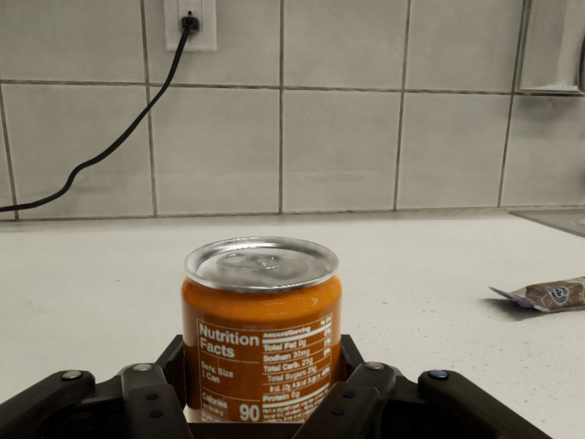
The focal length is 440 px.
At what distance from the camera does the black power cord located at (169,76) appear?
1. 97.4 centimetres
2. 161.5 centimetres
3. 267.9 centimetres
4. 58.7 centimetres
4
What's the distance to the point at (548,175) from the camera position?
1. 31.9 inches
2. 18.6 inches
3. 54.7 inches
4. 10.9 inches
1
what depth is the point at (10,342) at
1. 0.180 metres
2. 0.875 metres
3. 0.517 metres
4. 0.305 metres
4
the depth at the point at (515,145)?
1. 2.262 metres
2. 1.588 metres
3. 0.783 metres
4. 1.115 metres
3
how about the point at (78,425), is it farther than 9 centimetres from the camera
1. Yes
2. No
1
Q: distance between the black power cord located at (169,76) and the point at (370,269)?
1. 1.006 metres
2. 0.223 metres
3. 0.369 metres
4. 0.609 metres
3
